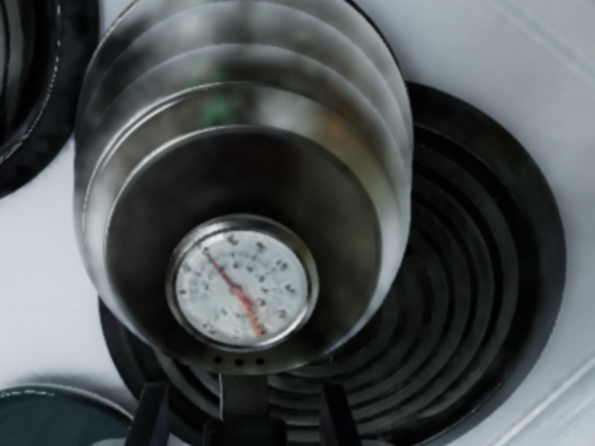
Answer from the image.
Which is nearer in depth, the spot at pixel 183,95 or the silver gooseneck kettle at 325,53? The spot at pixel 183,95.
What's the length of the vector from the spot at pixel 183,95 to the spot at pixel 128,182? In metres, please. Roughly 0.025 metres.
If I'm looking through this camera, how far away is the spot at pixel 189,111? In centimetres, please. Roughly 11.9 centimetres.
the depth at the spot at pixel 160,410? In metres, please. Roughly 0.156 metres.
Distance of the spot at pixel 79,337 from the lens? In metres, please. Roughly 0.270 metres.
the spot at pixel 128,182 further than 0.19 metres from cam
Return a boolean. False
